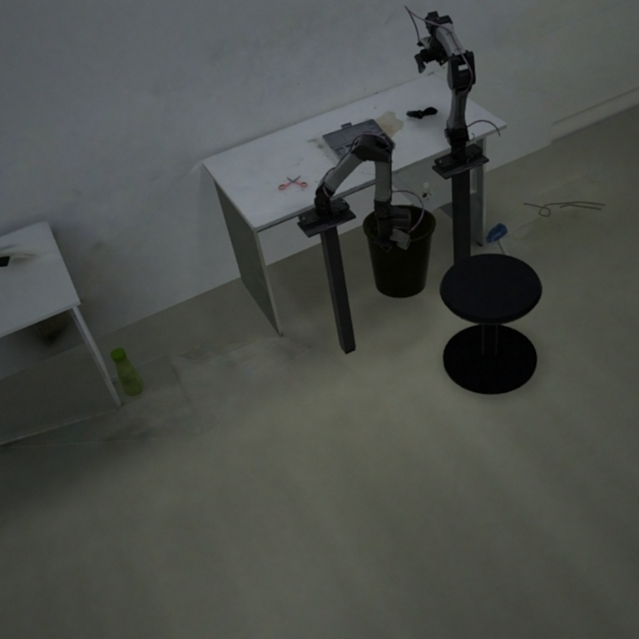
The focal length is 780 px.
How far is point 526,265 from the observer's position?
10.249ft

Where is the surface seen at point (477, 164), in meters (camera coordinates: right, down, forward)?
(0.640, -0.630, 3.158)

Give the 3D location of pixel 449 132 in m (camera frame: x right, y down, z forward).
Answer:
(0.518, -0.743, 3.093)

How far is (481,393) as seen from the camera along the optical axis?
3.247 metres

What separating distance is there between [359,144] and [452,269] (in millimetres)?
728

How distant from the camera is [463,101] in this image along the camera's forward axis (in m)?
2.951

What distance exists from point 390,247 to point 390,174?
344 millimetres

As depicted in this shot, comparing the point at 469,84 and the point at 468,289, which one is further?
the point at 468,289

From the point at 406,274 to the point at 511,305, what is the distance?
453mm

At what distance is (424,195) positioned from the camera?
11.532 ft

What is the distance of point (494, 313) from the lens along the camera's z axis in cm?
295.9

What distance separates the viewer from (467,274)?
3.132m

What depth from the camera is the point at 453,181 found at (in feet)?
10.657

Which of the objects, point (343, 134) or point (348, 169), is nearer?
point (348, 169)

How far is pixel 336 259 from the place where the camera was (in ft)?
10.332

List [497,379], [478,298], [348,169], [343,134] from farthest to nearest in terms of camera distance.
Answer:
[343,134] → [497,379] → [478,298] → [348,169]

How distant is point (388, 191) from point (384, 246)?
251 millimetres
